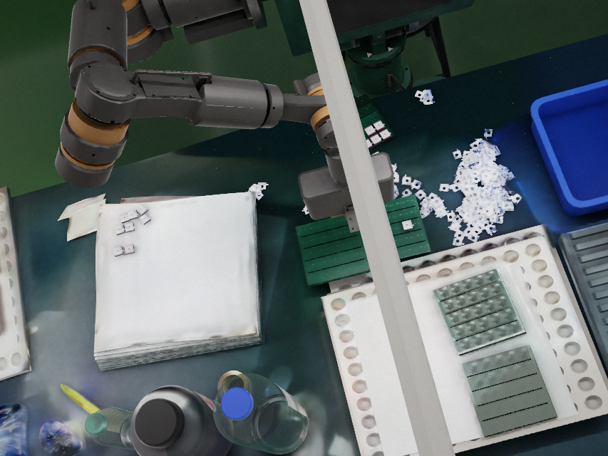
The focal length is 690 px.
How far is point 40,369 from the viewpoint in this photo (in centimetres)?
129.4

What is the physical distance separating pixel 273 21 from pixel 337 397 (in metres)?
1.629

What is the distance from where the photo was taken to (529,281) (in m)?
1.158

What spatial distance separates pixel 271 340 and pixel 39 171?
1480 mm

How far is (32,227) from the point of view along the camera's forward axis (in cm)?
140.9

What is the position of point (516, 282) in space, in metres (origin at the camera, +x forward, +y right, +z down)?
(1.160, 0.359, 0.092)

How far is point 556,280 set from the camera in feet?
3.776

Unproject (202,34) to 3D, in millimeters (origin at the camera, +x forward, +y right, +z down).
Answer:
(1104, -164, -311)

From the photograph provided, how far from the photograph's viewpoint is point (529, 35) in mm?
2245

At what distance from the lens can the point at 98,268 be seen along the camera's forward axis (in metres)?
1.281

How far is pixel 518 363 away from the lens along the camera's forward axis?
3.622ft

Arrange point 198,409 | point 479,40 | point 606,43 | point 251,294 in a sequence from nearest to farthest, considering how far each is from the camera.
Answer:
point 198,409, point 251,294, point 606,43, point 479,40

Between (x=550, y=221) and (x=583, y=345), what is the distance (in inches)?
9.28

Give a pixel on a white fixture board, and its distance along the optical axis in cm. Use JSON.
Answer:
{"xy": [568, 370], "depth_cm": 109.6}

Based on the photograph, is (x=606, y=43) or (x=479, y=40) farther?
(x=479, y=40)

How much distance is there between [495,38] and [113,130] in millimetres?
1791

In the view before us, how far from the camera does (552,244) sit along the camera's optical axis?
1204 mm

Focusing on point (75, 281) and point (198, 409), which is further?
point (75, 281)
